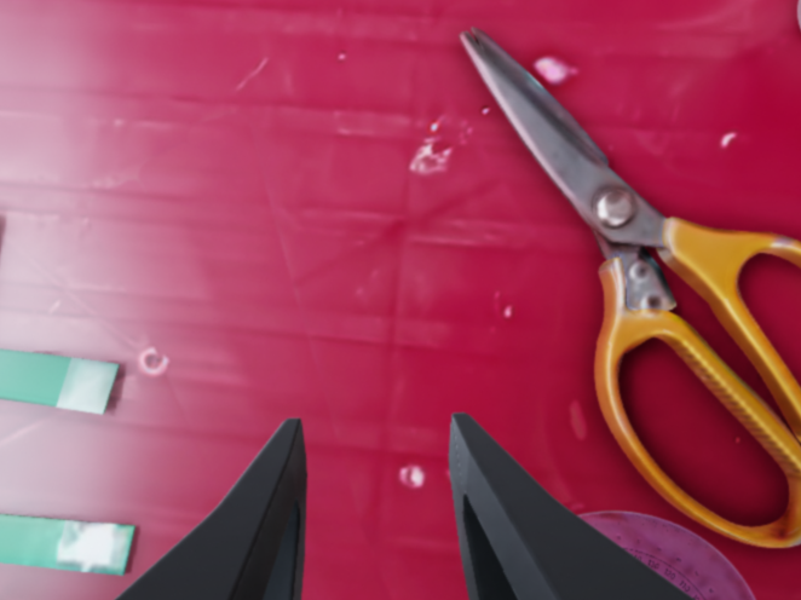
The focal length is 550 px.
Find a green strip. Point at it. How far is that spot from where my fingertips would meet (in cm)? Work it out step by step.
Where the fingertips would meet: pixel (376, 439), depth ≈ 10.8 cm
Green strip: pixel (94, 544), depth ≈ 19.9 cm
Ahead = object depth − fingertip depth = 19.9 − 10.8 = 9.1 cm
Right of the fingertips ≈ -9.6 cm
Down from the fingertips ≈ 6.0 cm
Distance = √(ahead² + right² + down²) = √(9.1² + (-9.6)² + 6.0²) = 14.5 cm
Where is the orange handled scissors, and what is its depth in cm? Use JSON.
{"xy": [629, 283], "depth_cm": 19.2}
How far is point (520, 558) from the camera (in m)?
0.064
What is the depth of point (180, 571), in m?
0.060
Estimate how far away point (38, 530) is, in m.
0.200
